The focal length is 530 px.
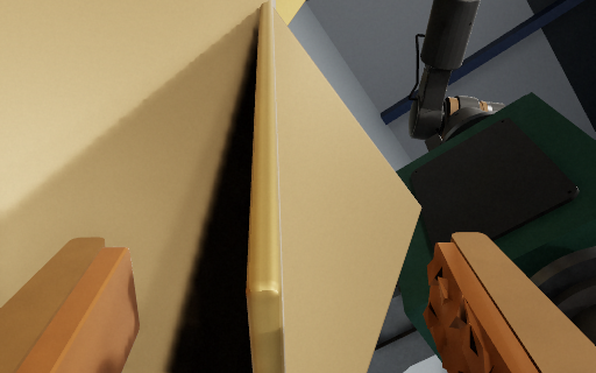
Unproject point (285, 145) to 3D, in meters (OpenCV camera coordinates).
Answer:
(-0.004, -0.012, 0.151)

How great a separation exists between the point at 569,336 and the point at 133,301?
0.158 ft

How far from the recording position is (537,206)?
50.5 cm

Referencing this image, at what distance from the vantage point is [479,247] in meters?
0.062

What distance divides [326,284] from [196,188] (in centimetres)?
5.2

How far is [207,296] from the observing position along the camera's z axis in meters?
0.125

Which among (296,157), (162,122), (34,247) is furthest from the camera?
(296,157)

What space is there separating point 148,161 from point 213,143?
0.019m

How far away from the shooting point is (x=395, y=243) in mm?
184

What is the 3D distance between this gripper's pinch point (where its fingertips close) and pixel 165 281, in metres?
0.058

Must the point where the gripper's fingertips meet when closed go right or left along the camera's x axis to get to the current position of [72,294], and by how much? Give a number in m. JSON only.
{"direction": "left", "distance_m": 0.021}

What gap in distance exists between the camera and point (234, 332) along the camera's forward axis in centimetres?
12.9

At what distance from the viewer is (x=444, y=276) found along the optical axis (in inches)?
2.42

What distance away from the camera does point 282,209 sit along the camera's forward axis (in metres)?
0.147

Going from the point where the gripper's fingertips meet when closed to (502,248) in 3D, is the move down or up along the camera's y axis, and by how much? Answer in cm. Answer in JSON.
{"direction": "down", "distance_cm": 4.6}

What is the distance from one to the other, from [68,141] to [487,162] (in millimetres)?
592

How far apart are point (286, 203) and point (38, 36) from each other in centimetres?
7.4

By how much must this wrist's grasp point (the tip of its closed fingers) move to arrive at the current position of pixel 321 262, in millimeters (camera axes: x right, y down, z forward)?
(9, 10, 89)

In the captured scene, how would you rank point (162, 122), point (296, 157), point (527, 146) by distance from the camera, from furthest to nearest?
1. point (527, 146)
2. point (296, 157)
3. point (162, 122)

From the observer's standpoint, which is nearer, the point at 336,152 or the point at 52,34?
the point at 52,34

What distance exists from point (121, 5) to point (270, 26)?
1.40 inches

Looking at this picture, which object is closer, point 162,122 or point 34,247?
point 34,247

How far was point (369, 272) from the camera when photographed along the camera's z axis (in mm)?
171

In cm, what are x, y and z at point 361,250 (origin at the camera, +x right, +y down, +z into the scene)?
(2.0, 2.0, 17.0)

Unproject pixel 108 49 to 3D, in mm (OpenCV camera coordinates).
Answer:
(-41, -30, 114)

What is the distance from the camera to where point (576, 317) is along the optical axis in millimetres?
431

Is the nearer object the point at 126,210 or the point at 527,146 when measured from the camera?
the point at 126,210
